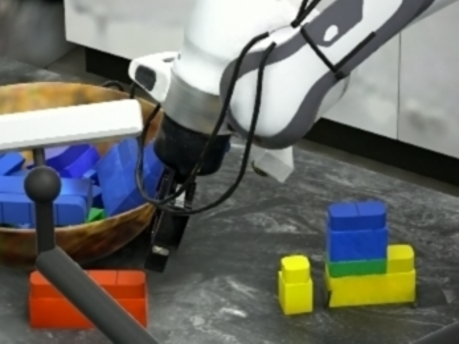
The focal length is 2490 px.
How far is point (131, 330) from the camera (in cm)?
200.7
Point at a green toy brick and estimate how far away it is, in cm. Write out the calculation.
Location: (333, 266)
Edge pixels: (325, 263), (387, 263)
Span in the image = 387 - 325 = 62 px
True span ≈ 6.6 cm
Depth = focal length · true span / span in the image = 2490 · 6.6 / 62 = 265.1 cm
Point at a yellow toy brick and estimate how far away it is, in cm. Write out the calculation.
Location: (400, 282)
Edge pixels: (325, 278), (415, 272)
Span in the image = √((415 - 325)² + (278 - 272)²) = 90 px
True span ≈ 9.7 cm
Depth = focal length · true span / span in the image = 2490 · 9.7 / 90 = 268.4 cm
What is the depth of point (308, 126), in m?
2.40
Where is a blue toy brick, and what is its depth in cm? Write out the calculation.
Location: (357, 230)
Edge pixels: (326, 233), (387, 229)
Span in the image = √((387 - 326)² + (233 - 229)²) = 61 px
True span ≈ 6.5 cm
Depth = focal length · true span / span in the image = 2490 · 6.5 / 61 = 265.3 cm
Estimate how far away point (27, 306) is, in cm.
274.2
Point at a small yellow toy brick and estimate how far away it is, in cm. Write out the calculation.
Location: (290, 301)
Edge pixels: (295, 255), (295, 313)
Span in the image = 313 - 255 = 58 px
True span ≈ 6.3 cm
Depth = focal length · true span / span in the image = 2490 · 6.3 / 58 = 270.5 cm
